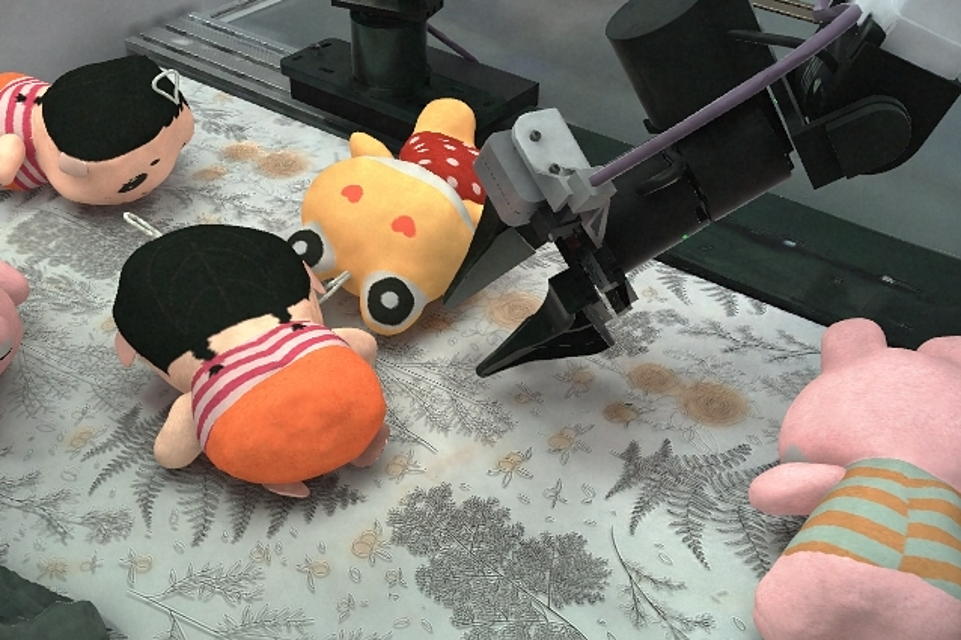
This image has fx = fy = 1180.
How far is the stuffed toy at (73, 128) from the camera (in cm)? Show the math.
True span ≈ 9.2 cm
Edges: (66, 73), (84, 203)
Span in the image = sqrt((84 - 66)^2 + (203 - 73)^2) = 131 px
Depth = focal length * true span / span in the image = 1180 * 9.2 / 131 = 82.9 cm
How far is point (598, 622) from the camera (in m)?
0.566
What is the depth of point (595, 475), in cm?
64.8
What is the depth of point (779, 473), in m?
0.580
